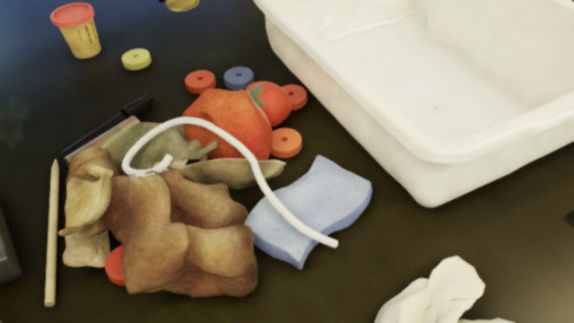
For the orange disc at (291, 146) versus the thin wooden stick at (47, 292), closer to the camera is the thin wooden stick.
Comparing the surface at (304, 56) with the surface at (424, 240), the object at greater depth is the surface at (304, 56).
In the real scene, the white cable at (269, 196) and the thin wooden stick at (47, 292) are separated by 198 millimeters, point to point.
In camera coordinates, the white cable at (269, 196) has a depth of 404 millimeters.
